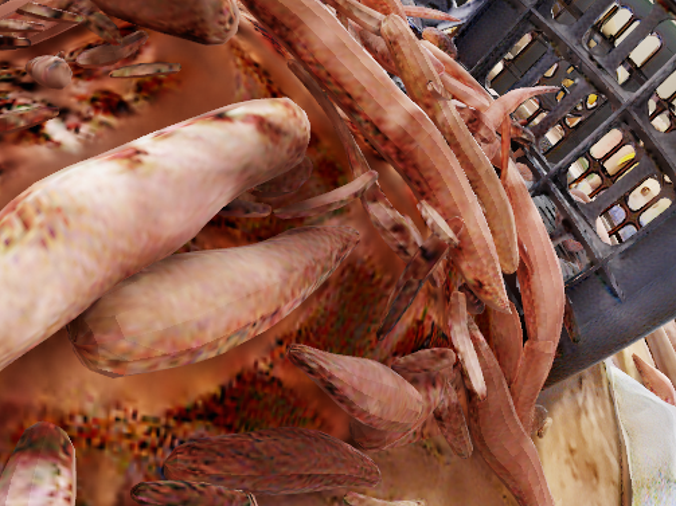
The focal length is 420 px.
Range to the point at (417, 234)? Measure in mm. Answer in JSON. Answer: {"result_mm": 116}
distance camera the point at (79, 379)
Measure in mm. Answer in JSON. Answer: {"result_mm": 71}
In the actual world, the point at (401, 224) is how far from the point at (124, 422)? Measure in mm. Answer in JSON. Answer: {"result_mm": 85}
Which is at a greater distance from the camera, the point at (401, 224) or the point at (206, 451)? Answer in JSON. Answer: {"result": "point at (401, 224)"}
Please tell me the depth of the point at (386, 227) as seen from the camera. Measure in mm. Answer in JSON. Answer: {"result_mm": 114}
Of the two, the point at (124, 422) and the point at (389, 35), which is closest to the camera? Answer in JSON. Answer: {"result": "point at (124, 422)"}
